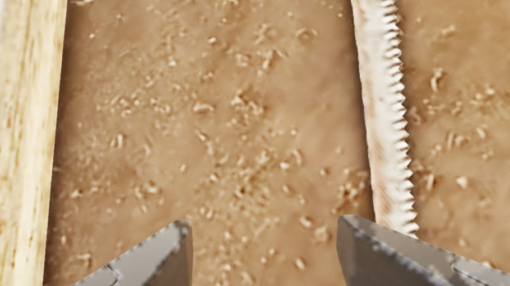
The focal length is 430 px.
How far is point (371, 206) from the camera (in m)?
0.175
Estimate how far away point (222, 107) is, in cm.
20.0
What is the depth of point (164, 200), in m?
0.191
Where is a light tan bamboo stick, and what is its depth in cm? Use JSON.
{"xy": [14, 139], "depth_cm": 17.4}
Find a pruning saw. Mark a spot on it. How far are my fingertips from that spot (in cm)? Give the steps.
Where the fingertips would meet: at (264, 237), depth ≈ 11.3 cm
Pruning saw: at (376, 73), depth ≈ 18.4 cm
Ahead = object depth - fingertip depth = 18.4 - 11.3 = 7.1 cm
Right of the fingertips ≈ 5.5 cm
Down from the fingertips ≈ -6.0 cm
Straight-line distance = √(ahead² + right² + down²) = √(7.1² + 5.5² + (-6.0)²) = 10.8 cm
